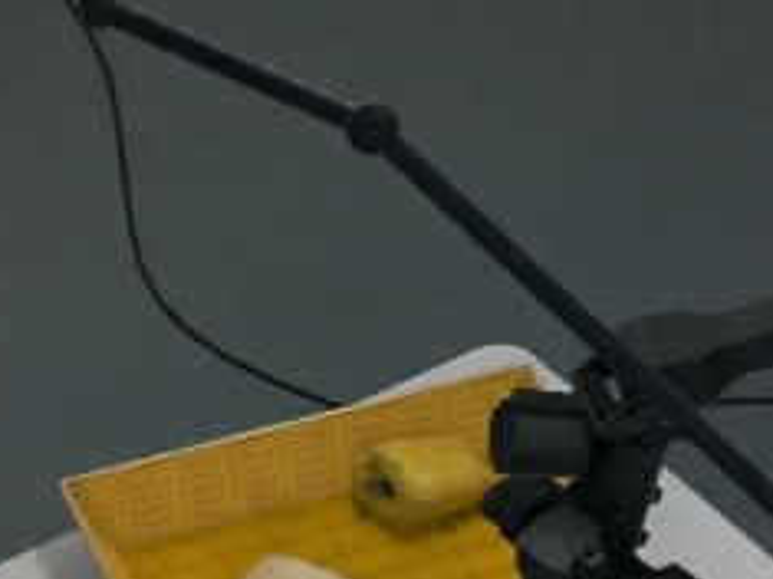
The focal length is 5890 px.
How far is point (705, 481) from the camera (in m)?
5.984
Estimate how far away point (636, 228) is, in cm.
632.3
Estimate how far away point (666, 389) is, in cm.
343.1
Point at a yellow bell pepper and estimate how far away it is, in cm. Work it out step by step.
Position in the image: (389, 475)
Opposite edges: (358, 497), (476, 458)
Size in pixels = √((476 - 358)² + (497 - 458)²) = 124 px
Real size ≈ 10.1 cm
Depth = focal length × real size / size in pixels = 5890 × 10.1 / 124 = 479.8 cm
